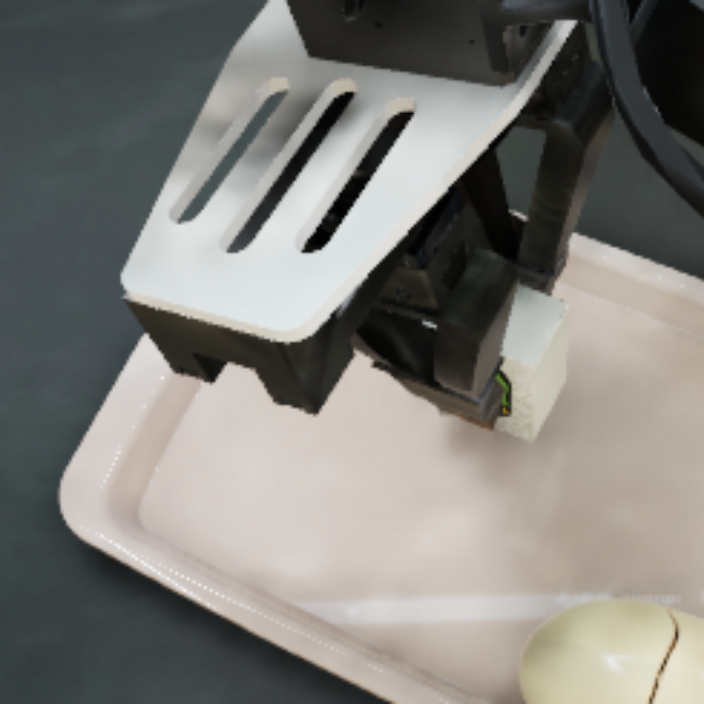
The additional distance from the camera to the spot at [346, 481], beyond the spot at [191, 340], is 130 millimeters.
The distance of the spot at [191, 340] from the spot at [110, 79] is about 254 millimeters.
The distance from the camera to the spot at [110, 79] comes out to 479 millimeters.
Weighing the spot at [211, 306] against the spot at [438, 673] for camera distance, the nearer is the spot at [211, 306].
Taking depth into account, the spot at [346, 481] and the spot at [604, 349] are 86 millimeters apart.
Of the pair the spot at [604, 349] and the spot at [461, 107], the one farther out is the spot at [604, 349].
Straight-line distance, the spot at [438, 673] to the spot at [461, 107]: 160 millimeters.
